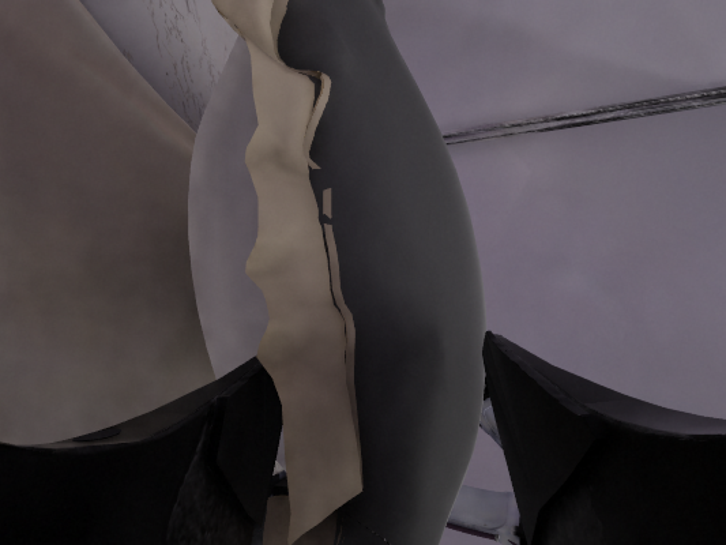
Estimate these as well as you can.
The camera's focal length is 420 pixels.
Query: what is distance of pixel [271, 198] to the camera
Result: 12.7 cm
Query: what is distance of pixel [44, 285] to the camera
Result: 25.9 cm
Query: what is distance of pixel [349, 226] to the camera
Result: 13.9 cm
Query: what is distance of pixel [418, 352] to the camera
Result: 14.4 cm
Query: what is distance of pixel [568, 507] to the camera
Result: 8.6 cm
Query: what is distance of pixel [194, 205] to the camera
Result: 25.1 cm
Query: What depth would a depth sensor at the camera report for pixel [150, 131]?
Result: 36.9 cm
